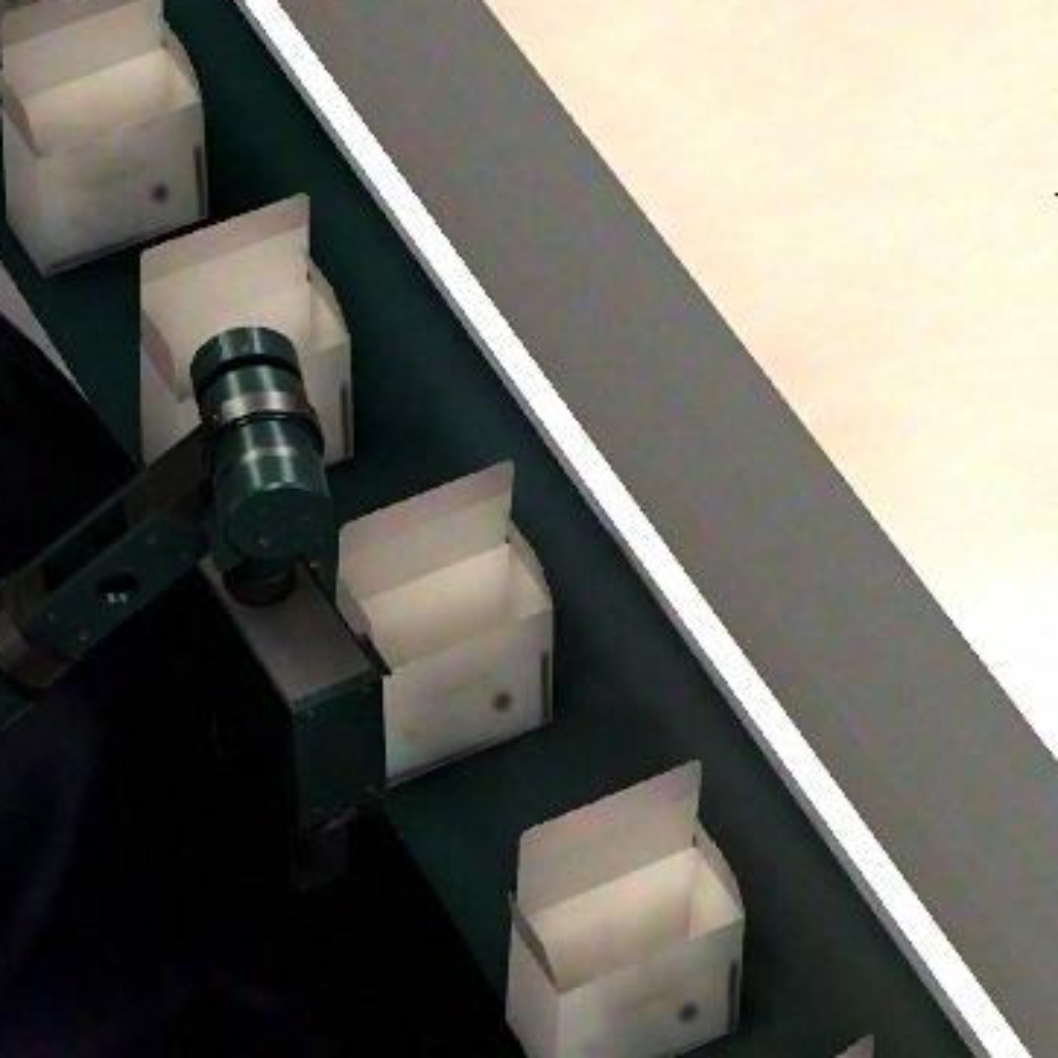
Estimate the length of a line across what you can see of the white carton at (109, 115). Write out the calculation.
Real span ≈ 11.4 cm
Endpoints: (3, 149), (198, 87)
Span in pixels = sqrt((198 - 3)^2 + (149 - 87)^2) = 205 px
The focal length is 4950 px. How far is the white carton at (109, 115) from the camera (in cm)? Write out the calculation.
Depth = focal length * real span / span in pixels = 4950 * 11.4 / 205 = 275.3 cm
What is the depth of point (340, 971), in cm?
243.1
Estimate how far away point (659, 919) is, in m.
2.43
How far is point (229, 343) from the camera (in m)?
2.06
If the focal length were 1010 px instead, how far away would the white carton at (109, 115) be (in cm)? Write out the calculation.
Depth = focal length * real span / span in pixels = 1010 * 11.4 / 205 = 56.2 cm
